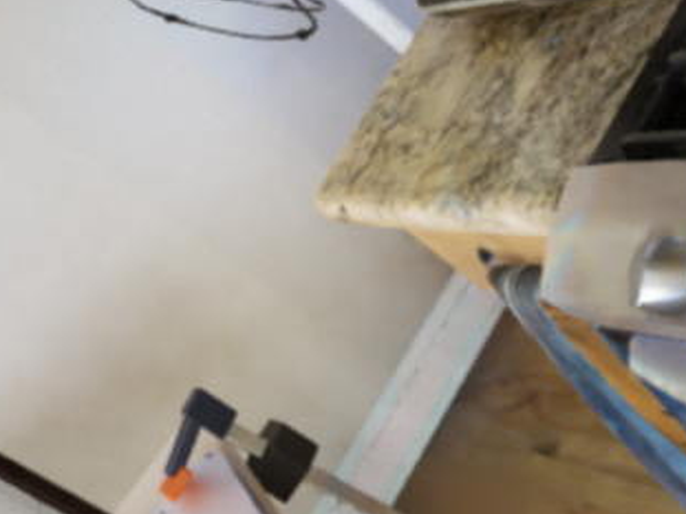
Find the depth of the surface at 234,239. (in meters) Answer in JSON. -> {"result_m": 2.47}
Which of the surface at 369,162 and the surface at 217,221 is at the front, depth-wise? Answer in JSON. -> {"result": "surface at 369,162"}
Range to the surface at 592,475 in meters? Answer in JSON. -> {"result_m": 2.19}
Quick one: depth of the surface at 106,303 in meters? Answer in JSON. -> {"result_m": 2.37}
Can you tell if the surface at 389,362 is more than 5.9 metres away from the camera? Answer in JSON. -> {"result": false}
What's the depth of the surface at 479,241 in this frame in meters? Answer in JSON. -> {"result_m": 1.16}
